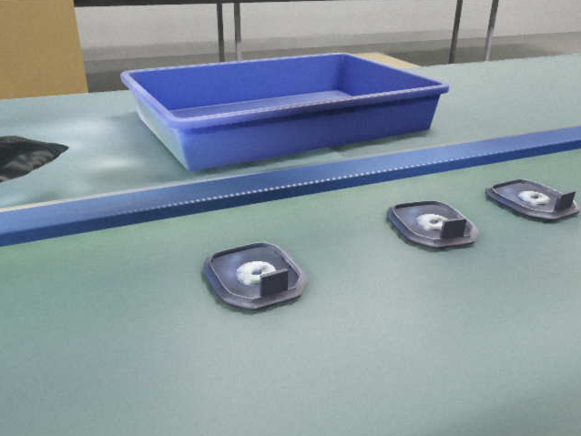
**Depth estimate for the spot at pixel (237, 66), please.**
0.694 meters

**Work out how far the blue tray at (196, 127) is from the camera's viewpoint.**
0.464 meters

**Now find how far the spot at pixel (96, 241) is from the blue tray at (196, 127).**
0.134 meters

